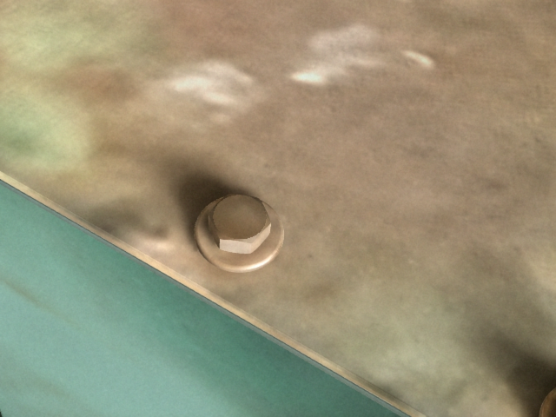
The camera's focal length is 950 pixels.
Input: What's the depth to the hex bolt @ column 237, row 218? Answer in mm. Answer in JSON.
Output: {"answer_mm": 246}
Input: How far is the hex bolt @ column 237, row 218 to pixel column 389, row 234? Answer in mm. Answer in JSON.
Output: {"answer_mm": 43}
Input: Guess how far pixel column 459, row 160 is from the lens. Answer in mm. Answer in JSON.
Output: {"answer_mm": 273}
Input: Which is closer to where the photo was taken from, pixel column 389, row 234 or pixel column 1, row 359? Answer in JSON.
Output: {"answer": "pixel column 389, row 234"}
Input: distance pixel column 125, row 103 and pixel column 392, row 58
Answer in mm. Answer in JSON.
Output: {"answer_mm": 83}
